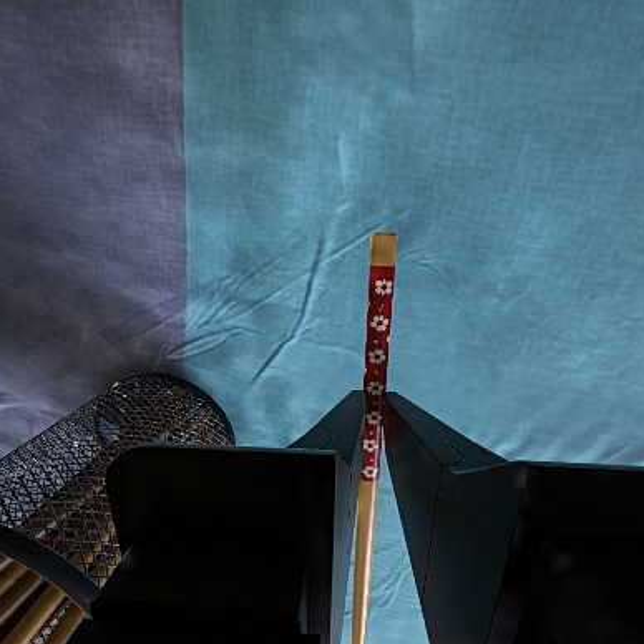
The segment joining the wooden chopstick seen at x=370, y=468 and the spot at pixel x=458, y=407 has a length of 7.6 centimetres.
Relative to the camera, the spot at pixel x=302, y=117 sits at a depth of 13.5 centimetres.
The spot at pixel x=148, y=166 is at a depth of 15.0 centimetres.
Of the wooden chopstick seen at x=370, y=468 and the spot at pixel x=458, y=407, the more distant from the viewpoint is the spot at pixel x=458, y=407.
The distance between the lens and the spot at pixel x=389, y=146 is 13.3 centimetres.
